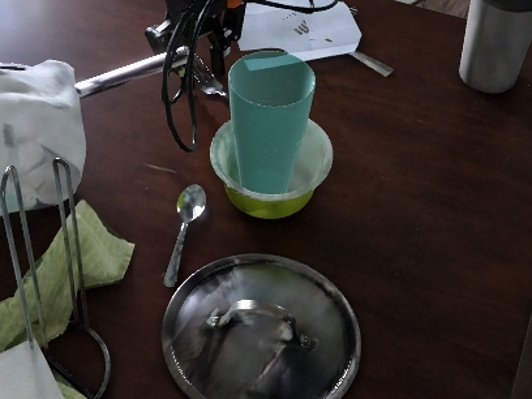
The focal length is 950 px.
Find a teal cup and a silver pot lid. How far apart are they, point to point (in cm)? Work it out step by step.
Teal cup: pixel (262, 112), depth ≈ 94.2 cm
Silver pot lid: pixel (279, 325), depth ≈ 93.0 cm
Offset across the image ≈ 20.8 cm
Depth offset = 94.2 − 93.0 = 1.2 cm
Straight-line distance = √(offset across the image² + depth offset²) = √(20.8² + 1.2²) = 20.8 cm
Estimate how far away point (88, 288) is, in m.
0.967
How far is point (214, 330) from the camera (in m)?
0.927
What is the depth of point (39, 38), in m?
1.284
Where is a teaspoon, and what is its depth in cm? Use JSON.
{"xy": [197, 197], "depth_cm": 106.4}
